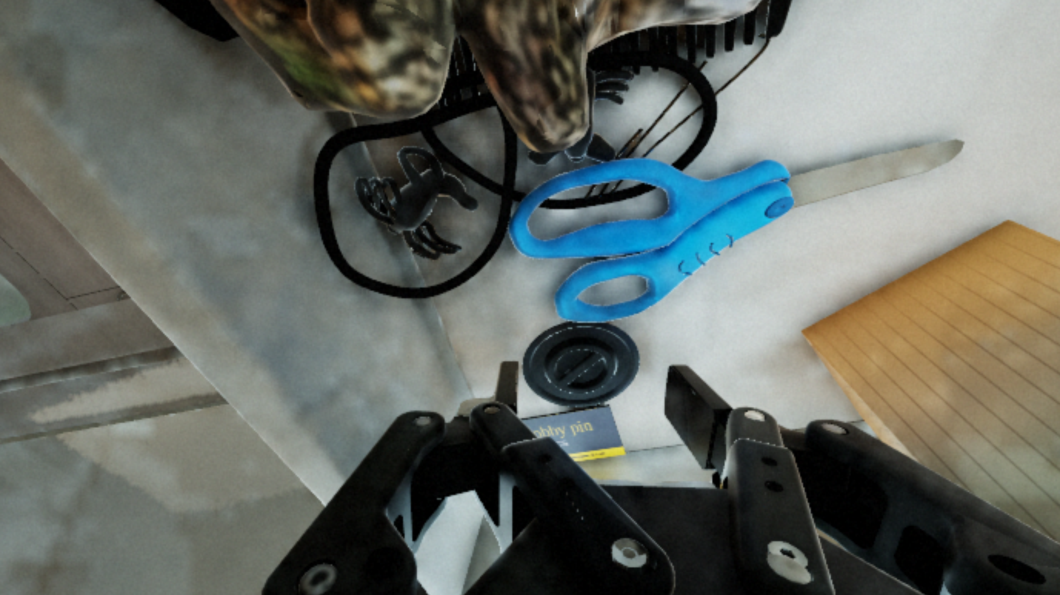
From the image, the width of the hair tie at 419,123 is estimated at 5.9 cm.
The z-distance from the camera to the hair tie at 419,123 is 11.3 cm.
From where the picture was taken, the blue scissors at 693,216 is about 13.3 cm away.
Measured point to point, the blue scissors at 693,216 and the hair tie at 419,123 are 8.8 cm apart.
